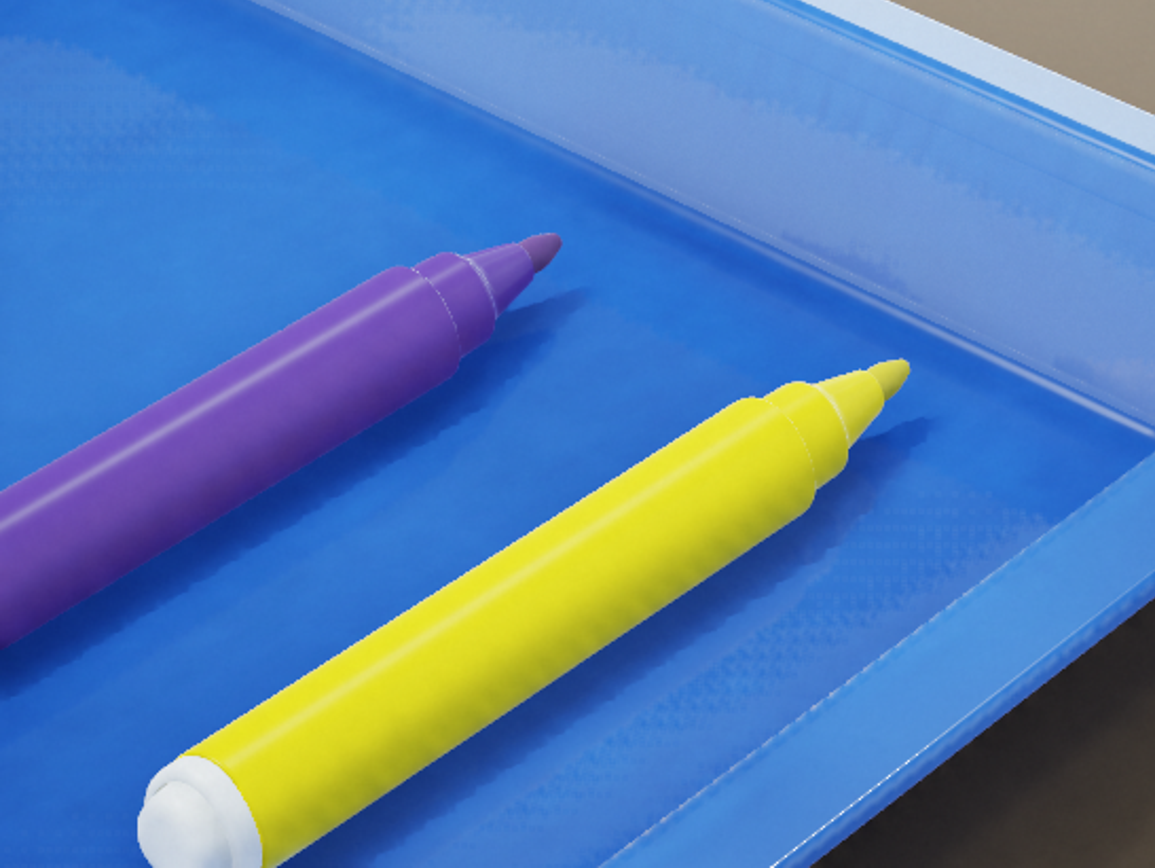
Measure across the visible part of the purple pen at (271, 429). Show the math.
True size ≈ 1.5 cm
Edges: (230, 360), (297, 472)
Size in the image = √((297 − 230)² + (472 − 360)²) = 131 px
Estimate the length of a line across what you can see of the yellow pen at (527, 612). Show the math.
True size ≈ 1.5 cm
Edges: (492, 557), (566, 673)
Size in the image = √((566 − 492)² + (673 − 557)²) = 138 px
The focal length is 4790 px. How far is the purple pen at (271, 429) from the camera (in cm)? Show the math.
Distance = focal length × true size / size in the image = 4790 × 1.5 / 131 = 54.8 cm
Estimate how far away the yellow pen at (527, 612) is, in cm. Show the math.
Distance = focal length × true size / size in the image = 4790 × 1.5 / 138 = 52.1 cm
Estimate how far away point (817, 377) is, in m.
0.597
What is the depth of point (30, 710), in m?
0.532
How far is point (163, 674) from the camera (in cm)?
53.9
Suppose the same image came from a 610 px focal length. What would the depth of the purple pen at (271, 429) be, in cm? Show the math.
Distance = focal length × true size / size in the image = 610 × 1.5 / 131 = 7.0 cm
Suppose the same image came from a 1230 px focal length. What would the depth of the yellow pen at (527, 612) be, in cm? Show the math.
Distance = focal length × true size / size in the image = 1230 × 1.5 / 138 = 13.4 cm
